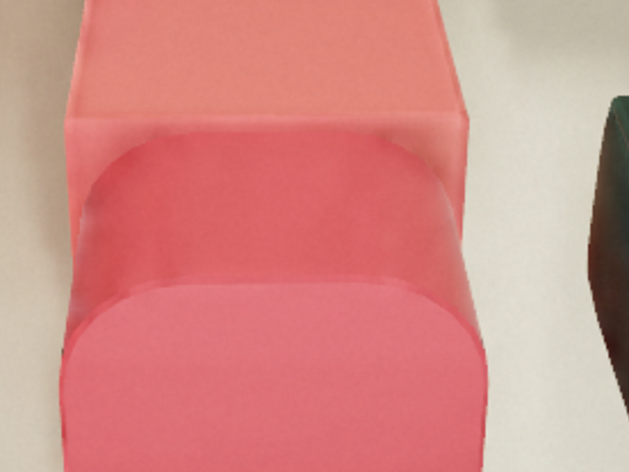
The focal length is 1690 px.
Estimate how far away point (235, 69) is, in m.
0.135
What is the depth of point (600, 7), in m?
0.166
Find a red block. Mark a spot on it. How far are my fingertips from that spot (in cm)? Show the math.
Where the fingertips would meet: at (204, 123), depth ~ 15.5 cm
Red block: at (295, 199), depth ~ 11.9 cm
Forward = object depth - fingertip depth = 11.9 - 15.5 = -3.6 cm
Right of the fingertips ~ 0.7 cm
Down from the fingertips ~ 0.4 cm
Distance = sqrt(forward**2 + right**2 + down**2) = sqrt((-3.6)**2 + 0.7**2 + 0.4**2) = 3.7 cm
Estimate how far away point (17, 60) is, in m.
0.169
